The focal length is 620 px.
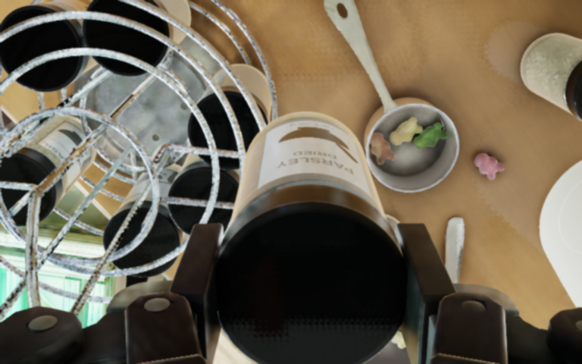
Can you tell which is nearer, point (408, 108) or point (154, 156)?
point (154, 156)

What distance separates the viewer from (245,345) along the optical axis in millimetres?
145

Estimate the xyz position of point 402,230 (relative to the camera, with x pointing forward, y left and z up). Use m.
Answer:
(0.150, -0.027, -0.012)

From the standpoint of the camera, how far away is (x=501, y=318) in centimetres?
10.9

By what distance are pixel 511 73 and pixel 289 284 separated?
1.147 feet

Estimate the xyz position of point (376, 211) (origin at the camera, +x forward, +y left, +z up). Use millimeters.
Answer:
(144, -20, -7)

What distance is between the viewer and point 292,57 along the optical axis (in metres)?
0.432

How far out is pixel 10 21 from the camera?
1.048 feet

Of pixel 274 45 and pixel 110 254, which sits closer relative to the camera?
pixel 110 254

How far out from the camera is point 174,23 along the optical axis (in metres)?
0.257

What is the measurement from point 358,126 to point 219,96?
17.5cm

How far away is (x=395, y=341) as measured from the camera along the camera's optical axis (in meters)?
0.499

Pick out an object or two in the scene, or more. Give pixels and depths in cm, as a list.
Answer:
- yellow jelly sweet [408, 134]: 44.1 cm
- metal spice rack [143, 126]: 43.6 cm

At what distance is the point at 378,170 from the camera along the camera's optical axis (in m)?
0.452

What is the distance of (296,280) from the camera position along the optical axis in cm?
13.9

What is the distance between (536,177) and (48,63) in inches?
13.52

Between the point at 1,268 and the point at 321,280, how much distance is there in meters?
0.514
